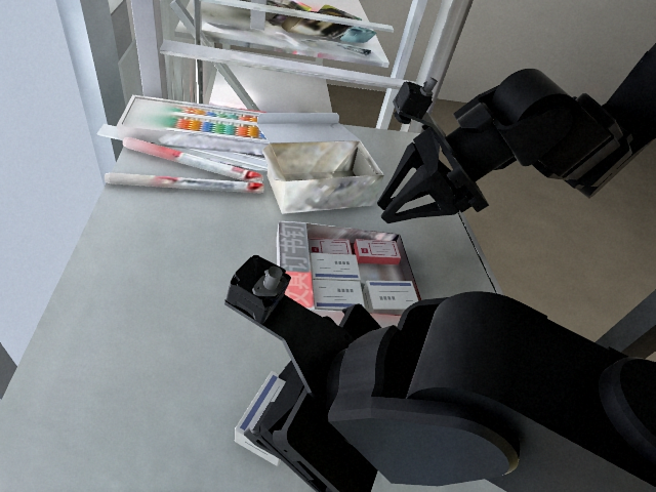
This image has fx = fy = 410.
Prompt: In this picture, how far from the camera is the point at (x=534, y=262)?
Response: 78.2 in

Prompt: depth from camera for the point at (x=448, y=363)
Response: 6.7 in

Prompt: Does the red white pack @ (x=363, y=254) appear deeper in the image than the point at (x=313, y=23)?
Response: nope

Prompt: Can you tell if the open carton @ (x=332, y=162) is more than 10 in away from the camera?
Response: yep

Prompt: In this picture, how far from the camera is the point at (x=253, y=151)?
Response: 24.5 in

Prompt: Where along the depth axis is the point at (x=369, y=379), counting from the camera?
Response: 7.8 in

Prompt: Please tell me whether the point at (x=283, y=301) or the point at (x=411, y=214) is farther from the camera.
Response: the point at (x=411, y=214)

